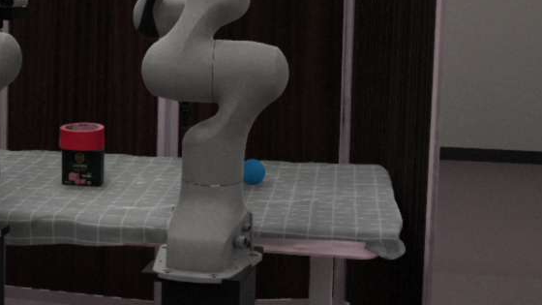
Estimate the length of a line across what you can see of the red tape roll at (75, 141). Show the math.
Physical size ~ 9.9 cm
Opposite edges: (60, 136), (104, 136)
Apparent size = 104 - 60 = 44 px
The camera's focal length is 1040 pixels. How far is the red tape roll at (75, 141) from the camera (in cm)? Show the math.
Depth = focal length * physical size / apparent size = 1040 * 9.9 / 44 = 234.0 cm
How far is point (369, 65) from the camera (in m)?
2.76
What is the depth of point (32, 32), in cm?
286.3
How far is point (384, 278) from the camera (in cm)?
271.2
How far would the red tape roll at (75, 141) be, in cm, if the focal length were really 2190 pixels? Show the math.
Depth = focal length * physical size / apparent size = 2190 * 9.9 / 44 = 492.8 cm
